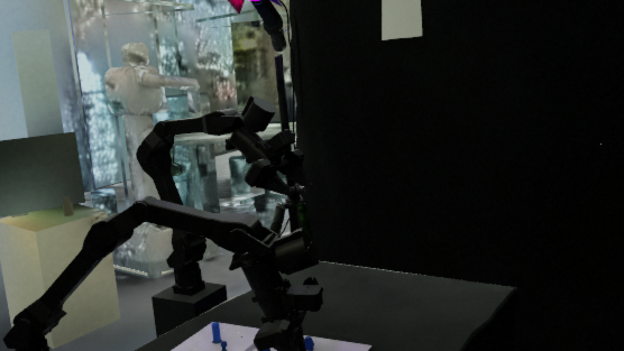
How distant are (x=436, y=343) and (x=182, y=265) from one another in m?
0.677

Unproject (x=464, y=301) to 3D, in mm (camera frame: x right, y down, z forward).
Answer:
(348, 291, 1530)

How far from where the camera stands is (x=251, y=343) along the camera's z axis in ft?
4.361

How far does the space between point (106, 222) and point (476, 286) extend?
908mm

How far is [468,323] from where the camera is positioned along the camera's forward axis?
54.97 inches

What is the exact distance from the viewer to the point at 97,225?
3.767ft

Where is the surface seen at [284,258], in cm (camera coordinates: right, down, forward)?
(-4.8, 14.0, 110.2)

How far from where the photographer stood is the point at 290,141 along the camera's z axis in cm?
146.6

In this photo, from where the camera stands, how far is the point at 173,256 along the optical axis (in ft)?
5.444

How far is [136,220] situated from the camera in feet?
3.749

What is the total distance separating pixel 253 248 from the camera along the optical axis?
1.098m

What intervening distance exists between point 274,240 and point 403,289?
0.597 metres

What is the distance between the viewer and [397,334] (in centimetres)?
137.1

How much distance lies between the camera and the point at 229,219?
1121 millimetres

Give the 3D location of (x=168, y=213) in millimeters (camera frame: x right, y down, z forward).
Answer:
(-251, 67, 1134)
